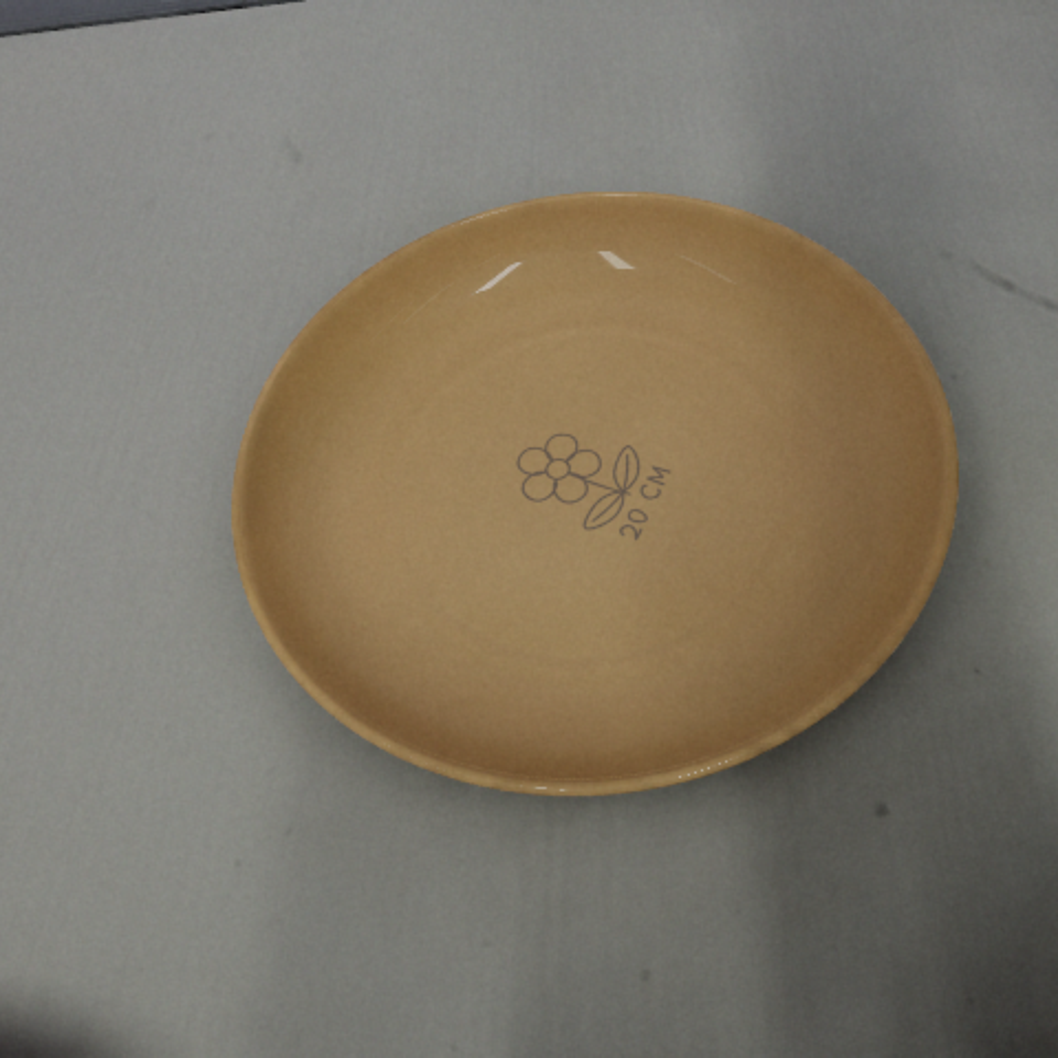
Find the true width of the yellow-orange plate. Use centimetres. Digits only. 19.9
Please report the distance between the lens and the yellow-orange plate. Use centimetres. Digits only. 24.9
